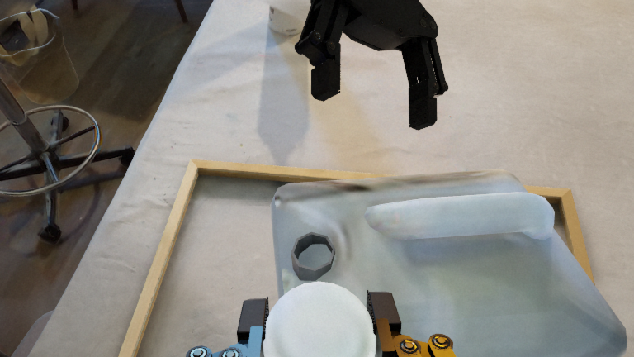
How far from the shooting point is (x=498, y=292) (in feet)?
0.822

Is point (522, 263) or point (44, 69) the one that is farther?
point (44, 69)

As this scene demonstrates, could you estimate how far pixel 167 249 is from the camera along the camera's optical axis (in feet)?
1.603

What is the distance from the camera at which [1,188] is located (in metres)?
1.479

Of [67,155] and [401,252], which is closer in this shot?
[401,252]

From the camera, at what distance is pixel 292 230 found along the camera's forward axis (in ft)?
0.954

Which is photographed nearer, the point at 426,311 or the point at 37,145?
the point at 426,311

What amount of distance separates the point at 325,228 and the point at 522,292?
0.363 ft

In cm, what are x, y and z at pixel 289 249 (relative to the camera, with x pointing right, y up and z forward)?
(-1.6, -4.2, 28.5)

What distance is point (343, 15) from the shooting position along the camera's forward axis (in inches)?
11.20

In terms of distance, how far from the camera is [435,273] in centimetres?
25.8

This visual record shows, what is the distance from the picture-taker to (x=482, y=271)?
0.846 feet

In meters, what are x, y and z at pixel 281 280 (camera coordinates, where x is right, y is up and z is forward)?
(-0.021, -0.059, 0.279)

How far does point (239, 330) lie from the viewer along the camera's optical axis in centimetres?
15.4

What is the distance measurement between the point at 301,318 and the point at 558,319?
16.1 cm

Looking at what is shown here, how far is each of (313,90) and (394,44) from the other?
7.8 cm

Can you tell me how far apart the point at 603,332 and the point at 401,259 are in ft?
0.361
